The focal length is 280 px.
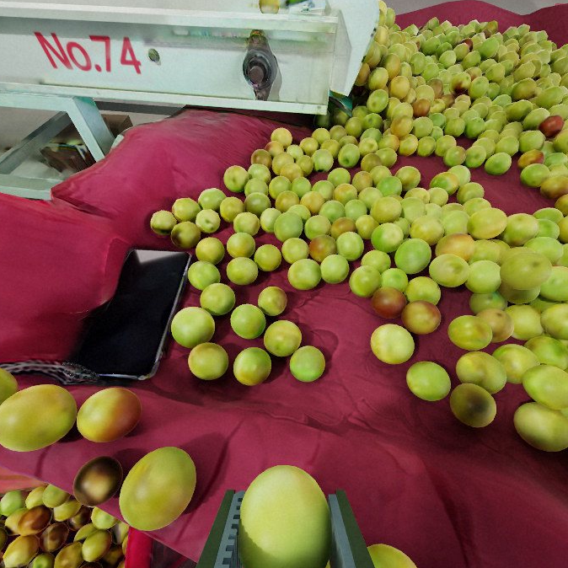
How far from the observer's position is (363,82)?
0.472 m

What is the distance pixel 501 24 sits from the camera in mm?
725

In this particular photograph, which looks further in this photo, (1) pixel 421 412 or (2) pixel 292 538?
(1) pixel 421 412

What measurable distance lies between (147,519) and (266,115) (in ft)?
1.895

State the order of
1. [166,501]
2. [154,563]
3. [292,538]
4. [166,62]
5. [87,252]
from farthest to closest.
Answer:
[166,62] → [87,252] → [154,563] → [166,501] → [292,538]

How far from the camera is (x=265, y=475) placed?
98 millimetres

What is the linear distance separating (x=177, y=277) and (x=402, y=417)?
266 mm

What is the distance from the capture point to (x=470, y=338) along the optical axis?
240 mm

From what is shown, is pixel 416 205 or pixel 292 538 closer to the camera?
pixel 292 538

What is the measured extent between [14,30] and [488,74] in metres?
0.847

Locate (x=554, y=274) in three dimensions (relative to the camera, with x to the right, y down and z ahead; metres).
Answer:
(0.245, -0.008, 0.249)

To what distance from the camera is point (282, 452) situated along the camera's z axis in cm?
16.8

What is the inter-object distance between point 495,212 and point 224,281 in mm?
296

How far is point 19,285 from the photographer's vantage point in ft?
0.767

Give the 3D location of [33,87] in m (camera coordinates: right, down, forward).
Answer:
(-0.444, -0.347, 0.501)

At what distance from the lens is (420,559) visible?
0.452 ft

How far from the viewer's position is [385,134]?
0.480 metres

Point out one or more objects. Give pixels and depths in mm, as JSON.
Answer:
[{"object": "yellow-green fruit", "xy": [295, 530], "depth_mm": 83}]
